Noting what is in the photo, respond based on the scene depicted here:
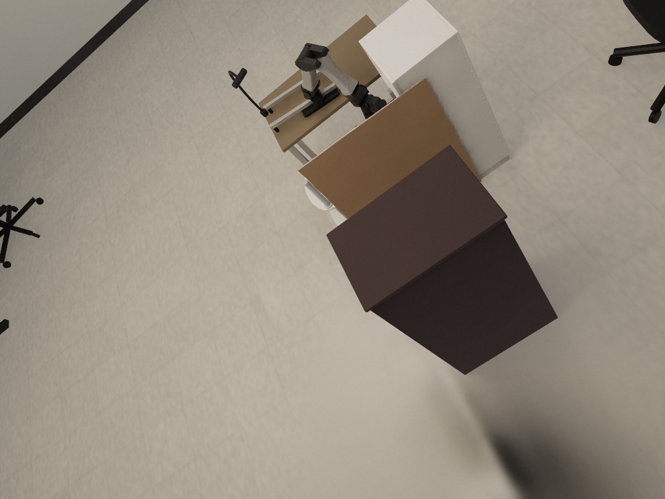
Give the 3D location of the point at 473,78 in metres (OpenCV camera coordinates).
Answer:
(0.551, -0.670, 2.094)

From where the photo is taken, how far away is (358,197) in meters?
2.359

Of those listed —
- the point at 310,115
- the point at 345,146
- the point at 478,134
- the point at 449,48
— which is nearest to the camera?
the point at 449,48

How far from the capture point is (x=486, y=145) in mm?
2434

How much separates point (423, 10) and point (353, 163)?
0.631 m

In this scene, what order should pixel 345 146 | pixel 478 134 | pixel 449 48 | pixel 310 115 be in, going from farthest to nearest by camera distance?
1. pixel 310 115
2. pixel 478 134
3. pixel 345 146
4. pixel 449 48

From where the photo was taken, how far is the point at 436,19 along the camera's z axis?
197.4cm

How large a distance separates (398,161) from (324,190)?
342 millimetres

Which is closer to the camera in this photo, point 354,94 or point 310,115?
point 354,94

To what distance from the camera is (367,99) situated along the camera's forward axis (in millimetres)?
2221

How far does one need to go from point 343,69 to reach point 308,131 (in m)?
0.344

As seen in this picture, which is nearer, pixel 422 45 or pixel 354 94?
pixel 422 45

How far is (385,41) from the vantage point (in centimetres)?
206.2

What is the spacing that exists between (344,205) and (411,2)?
0.854m

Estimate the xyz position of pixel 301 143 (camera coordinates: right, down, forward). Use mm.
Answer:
(-178, -595, 3015)

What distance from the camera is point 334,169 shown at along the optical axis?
217.3cm

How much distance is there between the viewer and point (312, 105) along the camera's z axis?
251.4 centimetres

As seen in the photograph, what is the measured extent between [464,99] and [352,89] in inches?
17.95

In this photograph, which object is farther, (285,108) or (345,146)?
(285,108)

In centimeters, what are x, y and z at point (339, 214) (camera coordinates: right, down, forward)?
(3.4, -17.1, 262.9)

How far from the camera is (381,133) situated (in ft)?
6.962

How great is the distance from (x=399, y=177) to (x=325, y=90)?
1.759 feet

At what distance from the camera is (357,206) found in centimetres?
240.2
